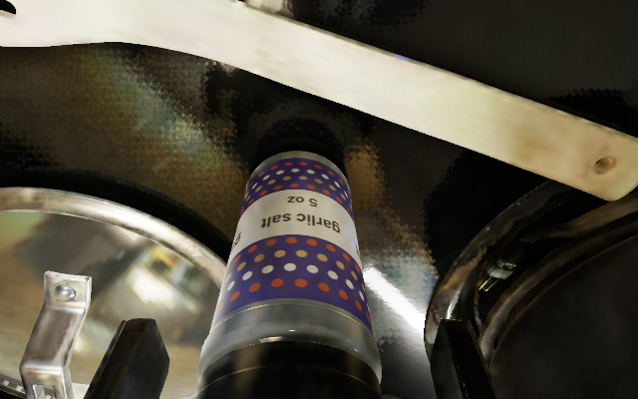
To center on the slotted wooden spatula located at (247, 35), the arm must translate left.
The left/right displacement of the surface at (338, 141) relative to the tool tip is 1.4 cm right.
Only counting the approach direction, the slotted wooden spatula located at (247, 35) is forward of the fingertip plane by 6.1 cm.
